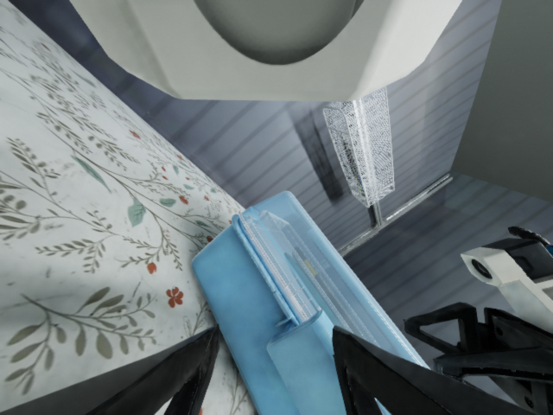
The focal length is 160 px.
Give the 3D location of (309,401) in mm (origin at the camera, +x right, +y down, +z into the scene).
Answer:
(20, 116, 97)

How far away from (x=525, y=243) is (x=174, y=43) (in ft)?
0.919

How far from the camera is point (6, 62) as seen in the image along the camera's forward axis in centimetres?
14.8

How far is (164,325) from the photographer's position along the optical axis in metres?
0.119

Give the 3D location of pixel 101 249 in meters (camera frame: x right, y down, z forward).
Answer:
(-0.125, 0.030, 0.116)

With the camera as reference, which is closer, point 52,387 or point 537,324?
point 52,387

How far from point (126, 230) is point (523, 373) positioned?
0.332 metres

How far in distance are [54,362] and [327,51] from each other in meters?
0.145

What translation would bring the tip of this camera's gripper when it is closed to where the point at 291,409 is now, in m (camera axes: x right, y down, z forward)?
(0.013, 0.091, 0.049)

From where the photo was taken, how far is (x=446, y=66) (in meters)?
0.518

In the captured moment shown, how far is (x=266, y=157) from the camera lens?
1.646ft

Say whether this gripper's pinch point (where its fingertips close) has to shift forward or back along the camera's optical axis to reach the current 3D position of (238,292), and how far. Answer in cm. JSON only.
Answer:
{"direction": "forward", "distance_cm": 7.7}

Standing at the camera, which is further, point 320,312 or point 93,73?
point 93,73

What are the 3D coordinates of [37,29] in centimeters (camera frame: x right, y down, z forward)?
(-31.8, -23.6, 21.7)

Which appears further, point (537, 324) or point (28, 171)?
point (537, 324)

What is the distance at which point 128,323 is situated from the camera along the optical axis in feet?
0.336

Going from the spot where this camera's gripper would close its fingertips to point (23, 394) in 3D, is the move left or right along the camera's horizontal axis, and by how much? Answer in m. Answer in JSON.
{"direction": "left", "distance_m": 0.097}

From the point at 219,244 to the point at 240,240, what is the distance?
0.025 m

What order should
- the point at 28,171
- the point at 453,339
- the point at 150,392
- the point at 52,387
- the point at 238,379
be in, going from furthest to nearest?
the point at 453,339 > the point at 238,379 > the point at 28,171 > the point at 52,387 > the point at 150,392

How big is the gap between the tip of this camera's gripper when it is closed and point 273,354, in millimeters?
48

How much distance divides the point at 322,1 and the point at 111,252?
0.567 feet

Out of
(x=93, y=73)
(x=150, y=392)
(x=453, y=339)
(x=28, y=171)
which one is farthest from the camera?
(x=453, y=339)

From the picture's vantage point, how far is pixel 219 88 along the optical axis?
0.015 meters

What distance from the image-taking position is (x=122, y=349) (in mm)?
93

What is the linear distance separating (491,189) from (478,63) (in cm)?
55.6

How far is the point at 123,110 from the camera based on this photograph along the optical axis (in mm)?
271

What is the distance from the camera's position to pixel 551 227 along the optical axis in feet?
1.985
